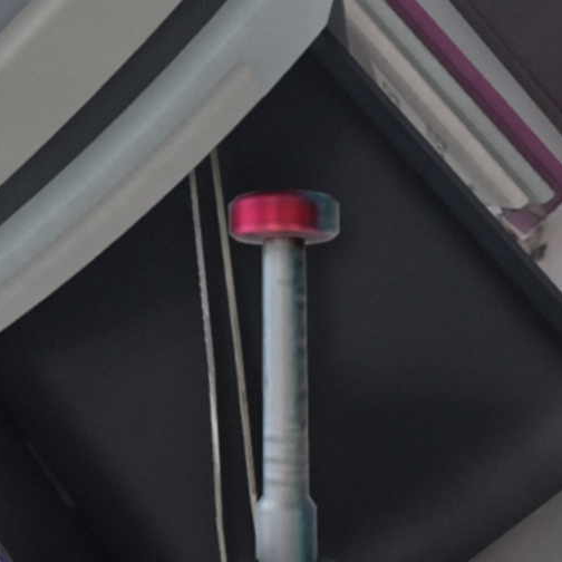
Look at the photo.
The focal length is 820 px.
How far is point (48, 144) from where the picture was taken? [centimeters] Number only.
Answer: 9.4
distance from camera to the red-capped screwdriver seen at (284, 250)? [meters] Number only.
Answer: 0.144
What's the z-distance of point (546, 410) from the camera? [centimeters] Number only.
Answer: 18.2
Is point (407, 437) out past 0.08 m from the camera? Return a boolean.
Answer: true
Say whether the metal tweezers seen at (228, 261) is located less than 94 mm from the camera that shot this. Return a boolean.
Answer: false
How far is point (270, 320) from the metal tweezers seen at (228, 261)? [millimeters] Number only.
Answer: 41
